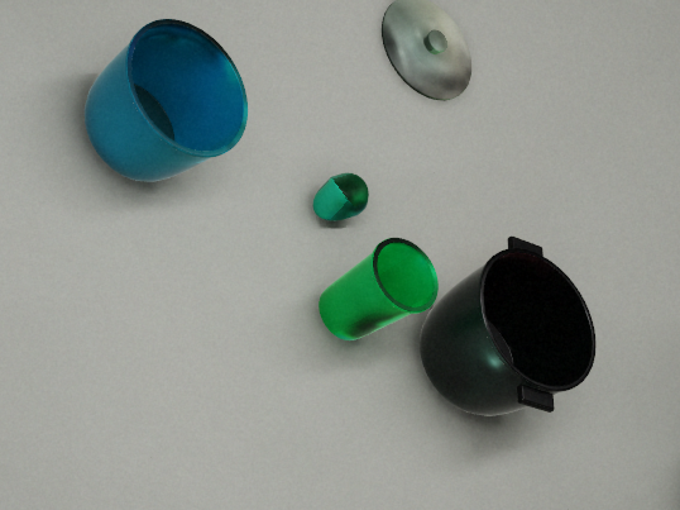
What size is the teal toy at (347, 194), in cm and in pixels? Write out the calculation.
Physical size ≈ 4.3 cm
Edges: (312, 204), (367, 190)
Size in pixels = √((367 − 312)² + (204 − 190)²) = 57 px
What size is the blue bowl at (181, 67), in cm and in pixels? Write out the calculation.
Physical size ≈ 12.0 cm
Edges: (88, 137), (234, 64)
Size in pixels = √((234 − 88)² + (137 − 64)²) = 163 px
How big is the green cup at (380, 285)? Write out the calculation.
Physical size ≈ 9.2 cm
Edges: (319, 311), (432, 263)
Size in pixels = √((432 − 319)² + (311 − 263)²) = 123 px
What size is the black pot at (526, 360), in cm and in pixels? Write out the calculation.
Physical size ≈ 13.6 cm
Edges: (446, 399), (574, 284)
Size in pixels = √((574 − 446)² + (399 − 284)²) = 172 px
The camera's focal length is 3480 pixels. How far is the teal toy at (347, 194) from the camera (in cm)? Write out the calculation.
Depth = focal length × physical size ÷ size in pixels = 3480 × 4.3 ÷ 57 = 262.5 cm
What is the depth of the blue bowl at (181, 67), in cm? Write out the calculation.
Depth = focal length × physical size ÷ size in pixels = 3480 × 12.0 ÷ 163 = 256.2 cm
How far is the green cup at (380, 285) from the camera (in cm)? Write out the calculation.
Depth = focal length × physical size ÷ size in pixels = 3480 × 9.2 ÷ 123 = 260.3 cm
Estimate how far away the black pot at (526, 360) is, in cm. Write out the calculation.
Depth = focal length × physical size ÷ size in pixels = 3480 × 13.6 ÷ 172 = 275.2 cm
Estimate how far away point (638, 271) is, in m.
2.846
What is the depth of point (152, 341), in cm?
250.2
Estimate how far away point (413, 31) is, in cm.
278.4
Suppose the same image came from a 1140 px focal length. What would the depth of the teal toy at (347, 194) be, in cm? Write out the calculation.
Depth = focal length × physical size ÷ size in pixels = 1140 × 4.3 ÷ 57 = 86.0 cm
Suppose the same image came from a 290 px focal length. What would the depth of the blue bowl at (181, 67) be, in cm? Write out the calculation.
Depth = focal length × physical size ÷ size in pixels = 290 × 12.0 ÷ 163 = 21.3 cm
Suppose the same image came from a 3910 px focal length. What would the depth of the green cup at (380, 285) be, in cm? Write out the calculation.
Depth = focal length × physical size ÷ size in pixels = 3910 × 9.2 ÷ 123 = 292.5 cm
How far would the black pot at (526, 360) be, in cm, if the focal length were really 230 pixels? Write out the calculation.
Depth = focal length × physical size ÷ size in pixels = 230 × 13.6 ÷ 172 = 18.2 cm
